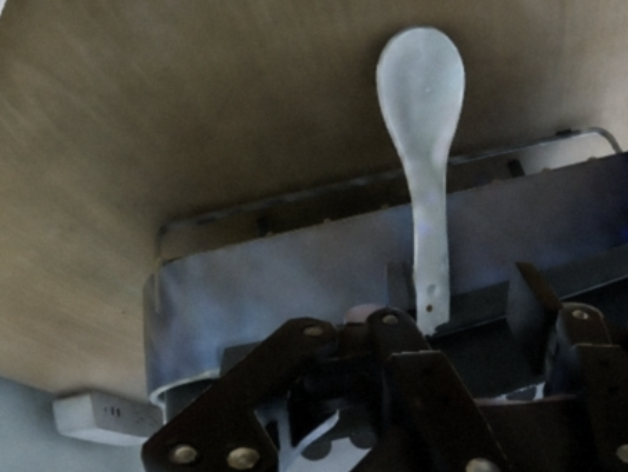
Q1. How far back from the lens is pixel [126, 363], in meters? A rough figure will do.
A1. roughly 0.57 m

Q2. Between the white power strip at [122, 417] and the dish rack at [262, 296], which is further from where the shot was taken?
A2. the white power strip

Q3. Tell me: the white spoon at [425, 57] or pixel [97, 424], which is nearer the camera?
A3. the white spoon at [425, 57]

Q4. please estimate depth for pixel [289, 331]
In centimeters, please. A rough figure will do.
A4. roughly 12 cm

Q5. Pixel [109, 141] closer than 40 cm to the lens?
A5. yes

